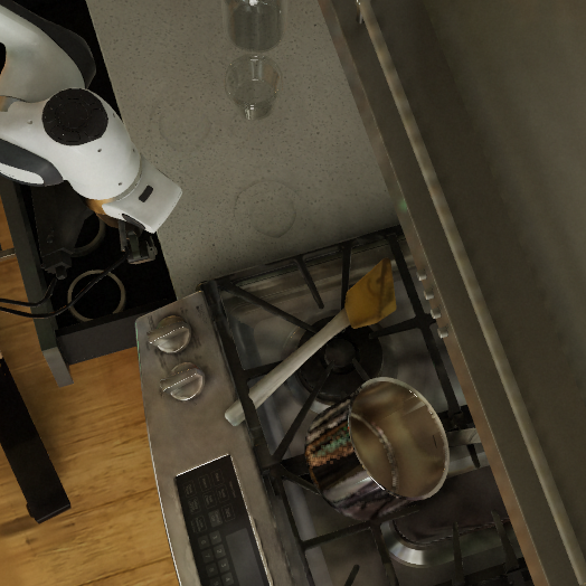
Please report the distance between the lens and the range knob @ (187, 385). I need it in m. 2.03
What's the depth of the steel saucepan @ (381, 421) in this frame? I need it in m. 1.99
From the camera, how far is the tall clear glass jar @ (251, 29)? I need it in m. 2.18
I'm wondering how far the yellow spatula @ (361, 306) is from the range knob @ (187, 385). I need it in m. 0.25
